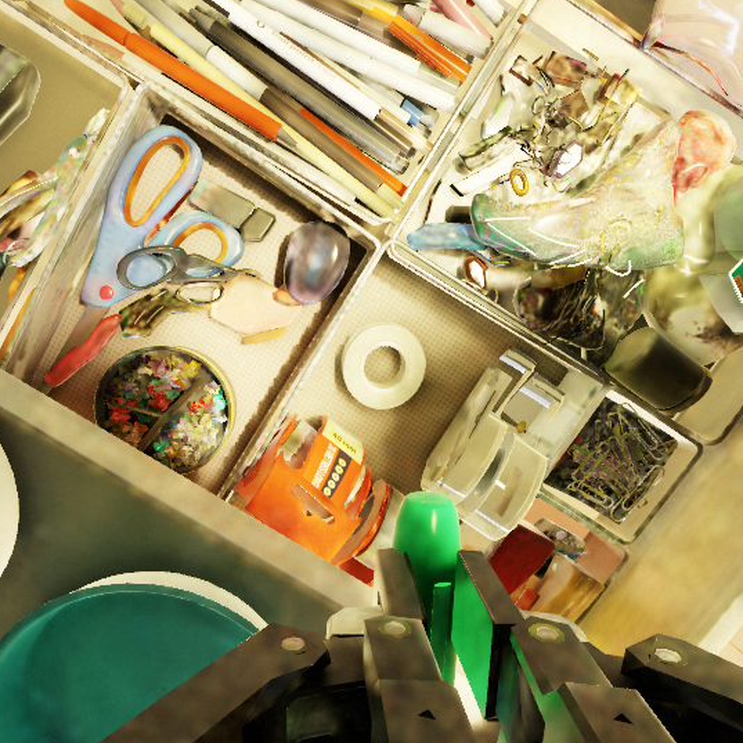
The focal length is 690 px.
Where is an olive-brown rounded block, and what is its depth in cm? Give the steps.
Location: (649, 356)
Edges: (619, 342), (698, 401)
Span in pixels = √((698 − 619)² + (401 − 342)²) = 99 px
Actual span ≈ 5.5 cm
Distance from the camera = focal length × actual span / span in pixels = 690 × 5.5 / 99 = 38.3 cm
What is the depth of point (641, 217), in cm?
37.2
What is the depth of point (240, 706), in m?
0.100
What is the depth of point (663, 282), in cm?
39.2
